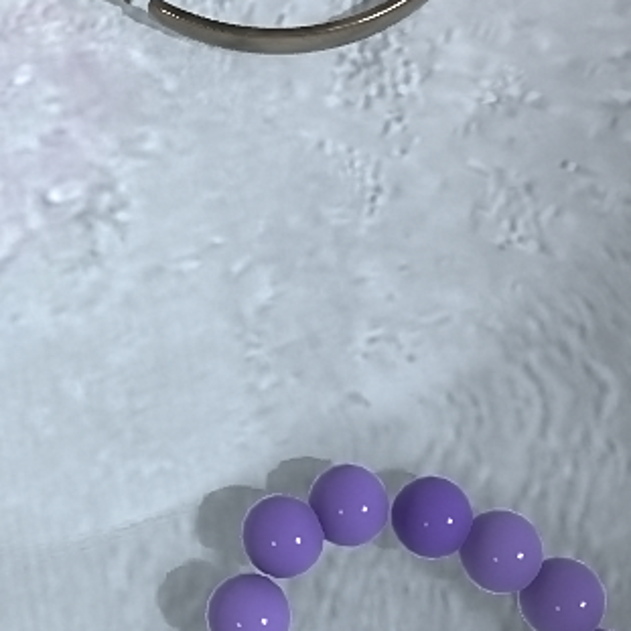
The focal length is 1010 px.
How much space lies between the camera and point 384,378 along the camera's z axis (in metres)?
0.132

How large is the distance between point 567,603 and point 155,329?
0.195 feet

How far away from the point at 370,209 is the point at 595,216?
1.20 inches

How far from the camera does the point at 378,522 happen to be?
0.120 metres

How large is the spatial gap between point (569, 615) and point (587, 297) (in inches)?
1.65

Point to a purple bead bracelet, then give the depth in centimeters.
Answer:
[514,552], 12.0 centimeters

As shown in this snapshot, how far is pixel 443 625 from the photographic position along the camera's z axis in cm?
12.9

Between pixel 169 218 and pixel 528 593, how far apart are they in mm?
64

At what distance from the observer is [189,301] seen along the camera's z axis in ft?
0.428

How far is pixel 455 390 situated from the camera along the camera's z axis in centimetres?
13.4

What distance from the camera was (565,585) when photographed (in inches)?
4.74

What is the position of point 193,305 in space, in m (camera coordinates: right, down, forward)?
(-0.016, -0.001, 0.130)

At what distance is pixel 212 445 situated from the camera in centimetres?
12.8

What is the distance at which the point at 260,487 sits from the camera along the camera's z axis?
0.128m

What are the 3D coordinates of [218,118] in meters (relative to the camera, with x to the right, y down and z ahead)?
(-0.013, -0.027, 0.135)
